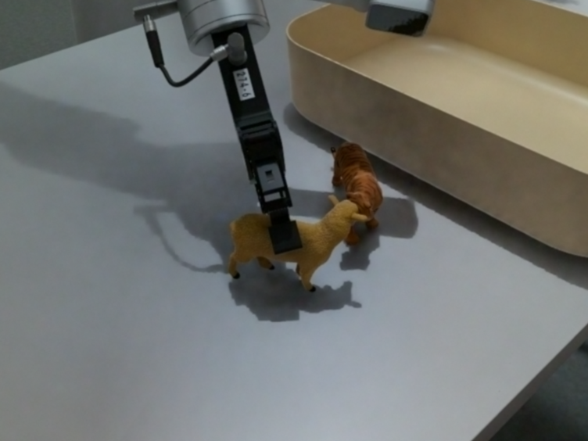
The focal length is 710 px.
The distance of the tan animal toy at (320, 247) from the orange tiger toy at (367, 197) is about 2.4in.
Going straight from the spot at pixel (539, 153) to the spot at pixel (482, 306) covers 4.3in.
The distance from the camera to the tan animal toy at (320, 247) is 17.6in.
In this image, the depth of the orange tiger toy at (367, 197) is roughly 19.2in.
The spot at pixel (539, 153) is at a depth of 18.9in.
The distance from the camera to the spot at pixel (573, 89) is 27.6in.
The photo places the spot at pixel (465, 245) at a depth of 20.8in.
